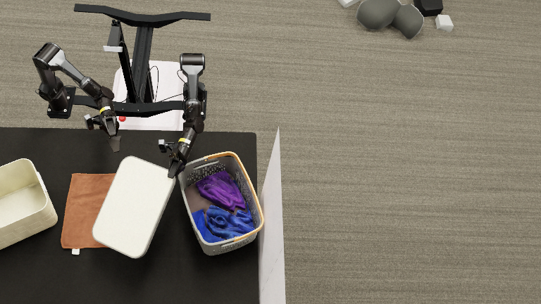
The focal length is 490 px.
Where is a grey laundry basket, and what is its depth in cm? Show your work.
Position in the image: (231, 160)
Edges: (206, 156), (236, 248)
Span in pixels = sqrt((236 - 206)^2 + (248 - 156)^2) = 97 px
True span ≈ 39.5 cm
Depth = focal length * true span / span in pixels = 490 * 39.5 / 97 = 199.5 cm
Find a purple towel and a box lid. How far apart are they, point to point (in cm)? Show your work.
Purple towel: pixel (216, 185), depth ≈ 207.4 cm
Box lid: pixel (129, 229), depth ≈ 181.9 cm
Difference in the image plane ≈ 32.6 cm
Depth difference = 207.4 - 181.9 = 25.5 cm
Total distance = sqrt(difference in the image plane^2 + depth difference^2) = sqrt(32.6^2 + 25.5^2) = 41.4 cm
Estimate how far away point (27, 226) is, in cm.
188.5
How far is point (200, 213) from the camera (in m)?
2.038
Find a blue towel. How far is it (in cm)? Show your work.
Position in the image: (239, 226)
Edges: (207, 223), (252, 219)
Span in pixels = sqrt((252 - 207)^2 + (223 - 219)^2) = 45 px
True span ≈ 18.9 cm
Depth = focal length * true span / span in pixels = 490 * 18.9 / 45 = 205.8 cm
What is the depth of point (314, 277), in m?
2.795
